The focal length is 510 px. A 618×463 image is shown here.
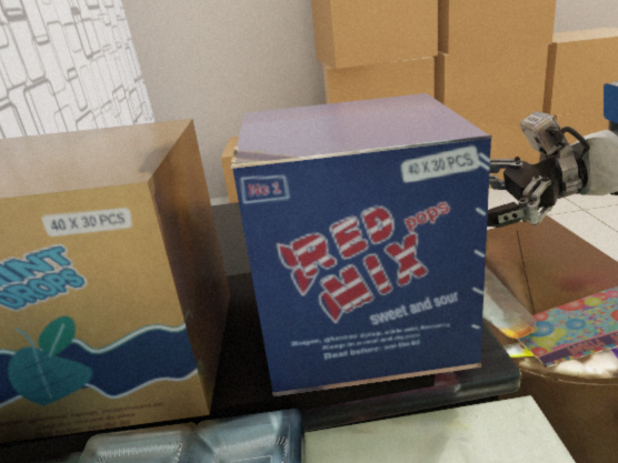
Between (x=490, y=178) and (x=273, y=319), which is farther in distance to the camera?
(x=490, y=178)

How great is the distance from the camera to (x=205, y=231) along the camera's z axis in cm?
65.2

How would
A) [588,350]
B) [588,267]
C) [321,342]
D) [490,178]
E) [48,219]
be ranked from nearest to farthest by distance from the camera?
[48,219], [321,342], [490,178], [588,350], [588,267]

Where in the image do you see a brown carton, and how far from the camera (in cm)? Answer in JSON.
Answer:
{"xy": [96, 247], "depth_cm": 46.7}

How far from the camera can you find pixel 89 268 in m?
0.48

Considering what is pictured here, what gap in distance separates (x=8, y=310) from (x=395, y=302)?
0.37 meters

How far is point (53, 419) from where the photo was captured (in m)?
0.55

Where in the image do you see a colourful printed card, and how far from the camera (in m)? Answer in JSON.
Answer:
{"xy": [616, 318], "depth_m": 0.772}

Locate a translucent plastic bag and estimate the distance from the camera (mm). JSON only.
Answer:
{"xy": [507, 305], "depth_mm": 800}

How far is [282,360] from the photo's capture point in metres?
0.56

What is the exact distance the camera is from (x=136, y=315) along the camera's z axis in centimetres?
50.1

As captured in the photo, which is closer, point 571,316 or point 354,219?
point 354,219

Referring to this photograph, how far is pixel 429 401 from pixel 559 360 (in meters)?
0.25

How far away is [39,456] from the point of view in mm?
568

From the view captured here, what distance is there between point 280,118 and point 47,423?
1.378 ft

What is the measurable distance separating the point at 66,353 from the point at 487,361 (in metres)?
0.47

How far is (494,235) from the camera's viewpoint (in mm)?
1046

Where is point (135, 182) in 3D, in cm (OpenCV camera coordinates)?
(-14.9, -4.2, 44.6)

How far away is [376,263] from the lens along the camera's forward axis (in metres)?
0.51

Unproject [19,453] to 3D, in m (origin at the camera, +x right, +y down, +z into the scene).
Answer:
(-0.309, 0.238, 0.562)
